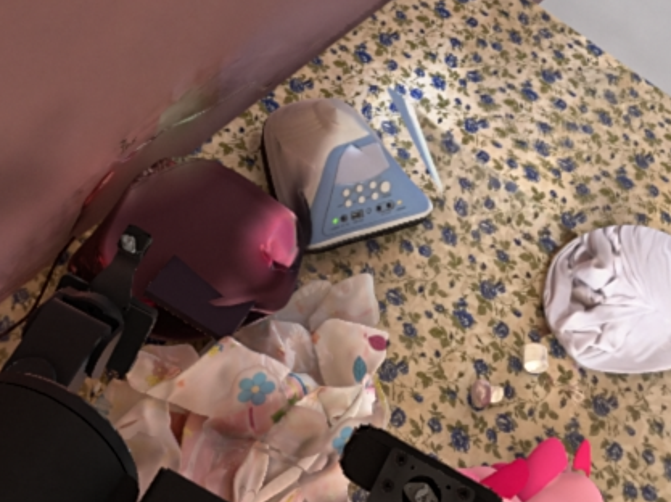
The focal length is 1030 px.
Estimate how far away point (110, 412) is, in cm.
116.9
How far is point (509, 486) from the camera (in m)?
1.192
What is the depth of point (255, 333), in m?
1.274
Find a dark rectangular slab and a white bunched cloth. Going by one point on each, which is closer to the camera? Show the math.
Dark rectangular slab: at (184, 287), depth ~ 119.9 cm
White bunched cloth: at (594, 300), depth ~ 145.8 cm
Comparison: 119.9 < 145.8
Closer to the camera: dark rectangular slab
